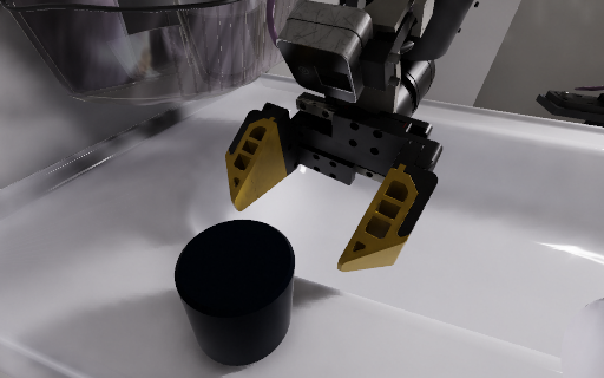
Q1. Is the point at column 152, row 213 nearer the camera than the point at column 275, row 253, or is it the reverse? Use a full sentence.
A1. Between the point at column 152, row 213 and the point at column 275, row 253, the lens is nearest to the point at column 275, row 253.

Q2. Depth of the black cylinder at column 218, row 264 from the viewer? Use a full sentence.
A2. As far as I can tell, the black cylinder at column 218, row 264 is 11.5 centimetres from the camera.

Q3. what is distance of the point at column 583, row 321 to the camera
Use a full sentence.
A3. Looking through the camera, the point at column 583, row 321 is about 10.2 centimetres away.

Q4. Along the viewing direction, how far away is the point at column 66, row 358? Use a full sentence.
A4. The point at column 66, row 358 sits 12.7 centimetres from the camera.

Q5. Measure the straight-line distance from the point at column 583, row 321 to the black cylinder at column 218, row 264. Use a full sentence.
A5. The 3D distance between the point at column 583, row 321 and the black cylinder at column 218, row 264 comes to 14.5 centimetres.

